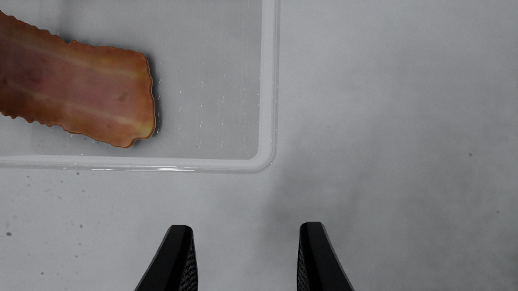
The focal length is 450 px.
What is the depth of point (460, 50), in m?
0.236
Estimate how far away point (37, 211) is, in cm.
23.4
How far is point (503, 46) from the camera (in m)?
0.236
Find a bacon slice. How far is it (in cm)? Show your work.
Location: (81, 85)
Opposite edges: (60, 126), (85, 44)
Apparent span = sqrt((85 - 60)**2 + (126 - 44)**2) = 86 px
Real span ~ 4.4 cm
Distance from the camera = focal length * real span / apparent span = 450 * 4.4 / 86 = 23.0 cm
